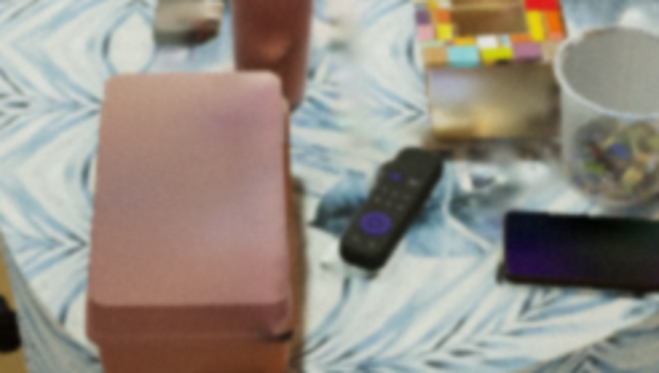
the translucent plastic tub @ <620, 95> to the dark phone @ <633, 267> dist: 0.17 m
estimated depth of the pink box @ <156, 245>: 1.30 m
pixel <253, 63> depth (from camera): 1.48 m
